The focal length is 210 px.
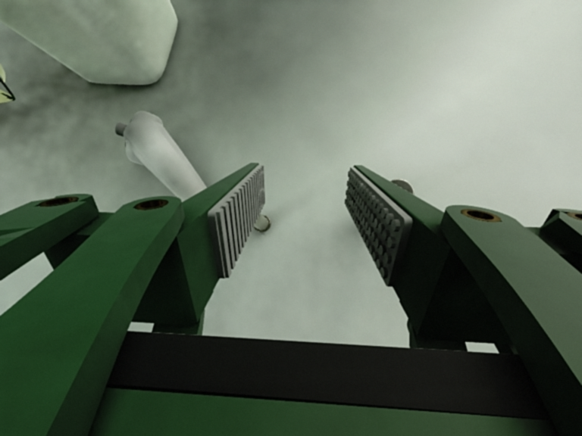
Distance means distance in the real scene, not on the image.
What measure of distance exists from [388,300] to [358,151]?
0.496ft

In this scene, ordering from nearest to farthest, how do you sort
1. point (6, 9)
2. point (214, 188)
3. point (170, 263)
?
point (170, 263)
point (214, 188)
point (6, 9)

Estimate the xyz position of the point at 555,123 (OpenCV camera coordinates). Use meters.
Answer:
(0.261, -0.093, 0.208)

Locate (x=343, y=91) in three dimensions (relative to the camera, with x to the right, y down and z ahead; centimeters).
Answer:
(6.0, -14.4, 24.1)

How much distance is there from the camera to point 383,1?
0.261 metres

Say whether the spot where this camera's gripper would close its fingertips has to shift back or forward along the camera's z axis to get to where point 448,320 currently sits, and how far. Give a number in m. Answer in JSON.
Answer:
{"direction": "back", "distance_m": 0.073}

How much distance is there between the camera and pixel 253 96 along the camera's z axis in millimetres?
252

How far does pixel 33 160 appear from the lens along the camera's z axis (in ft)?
0.878

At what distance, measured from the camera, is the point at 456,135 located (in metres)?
0.216

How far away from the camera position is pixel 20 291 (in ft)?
0.760

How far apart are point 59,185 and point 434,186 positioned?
425 mm

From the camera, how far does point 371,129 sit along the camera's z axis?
0.746 ft

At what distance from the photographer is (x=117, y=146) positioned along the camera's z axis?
258 mm

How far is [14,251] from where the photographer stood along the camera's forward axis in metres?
0.030

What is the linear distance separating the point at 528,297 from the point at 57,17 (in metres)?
0.349

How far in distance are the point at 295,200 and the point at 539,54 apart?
0.304 metres

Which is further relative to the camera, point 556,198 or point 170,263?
point 556,198

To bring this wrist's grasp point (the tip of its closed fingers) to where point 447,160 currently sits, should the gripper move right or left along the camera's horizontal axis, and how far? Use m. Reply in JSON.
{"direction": "right", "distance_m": 0.150}

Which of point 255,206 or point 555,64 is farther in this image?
point 555,64

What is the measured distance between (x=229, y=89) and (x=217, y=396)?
0.304 meters

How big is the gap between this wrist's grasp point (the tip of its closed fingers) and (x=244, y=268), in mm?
128

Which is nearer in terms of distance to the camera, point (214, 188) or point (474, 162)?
point (214, 188)

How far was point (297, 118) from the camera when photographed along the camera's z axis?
0.240 meters

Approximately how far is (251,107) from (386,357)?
0.276 meters

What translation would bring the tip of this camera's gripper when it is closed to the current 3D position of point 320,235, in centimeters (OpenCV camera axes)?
(2.2, 3.6, 9.2)

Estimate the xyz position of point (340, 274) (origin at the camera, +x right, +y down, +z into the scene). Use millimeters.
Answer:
(47, 54, 200)

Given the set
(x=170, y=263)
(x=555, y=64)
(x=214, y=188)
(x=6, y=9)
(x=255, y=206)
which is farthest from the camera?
(x=555, y=64)
